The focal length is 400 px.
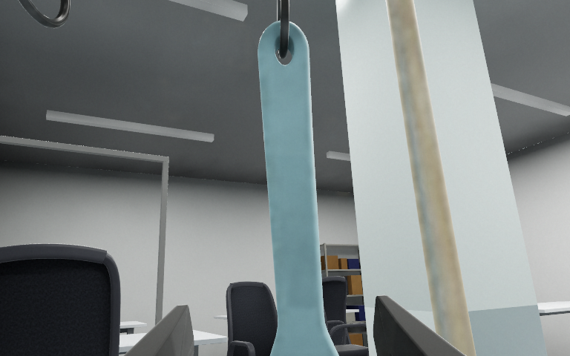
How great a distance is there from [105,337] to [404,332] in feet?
4.875

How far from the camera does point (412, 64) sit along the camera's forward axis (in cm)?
21.3

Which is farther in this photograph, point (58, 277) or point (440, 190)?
point (58, 277)

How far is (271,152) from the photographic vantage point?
0.529 ft

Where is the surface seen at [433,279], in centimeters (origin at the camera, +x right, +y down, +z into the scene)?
(6.9, 4.7, 18.5)

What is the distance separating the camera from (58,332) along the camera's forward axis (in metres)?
1.257

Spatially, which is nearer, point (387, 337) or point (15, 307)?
point (387, 337)

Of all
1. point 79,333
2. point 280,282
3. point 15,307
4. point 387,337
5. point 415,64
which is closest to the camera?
point 387,337

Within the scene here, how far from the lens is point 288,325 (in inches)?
5.59

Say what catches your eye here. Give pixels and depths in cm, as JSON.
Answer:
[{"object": "wooden hanging rack", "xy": [413, 104], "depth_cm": 20.7}, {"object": "light blue spatula", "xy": [290, 147], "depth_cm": 16.2}]

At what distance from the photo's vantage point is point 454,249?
0.613 feet

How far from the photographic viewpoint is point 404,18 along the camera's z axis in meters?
0.221

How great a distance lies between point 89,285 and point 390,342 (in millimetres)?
1411

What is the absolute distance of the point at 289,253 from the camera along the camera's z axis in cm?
14.9

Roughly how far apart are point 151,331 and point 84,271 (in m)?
1.377

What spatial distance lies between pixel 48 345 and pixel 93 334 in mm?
128

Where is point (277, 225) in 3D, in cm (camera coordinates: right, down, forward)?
(-0.3, 1.8, 15.3)

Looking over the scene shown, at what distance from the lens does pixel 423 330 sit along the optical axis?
8.2 centimetres
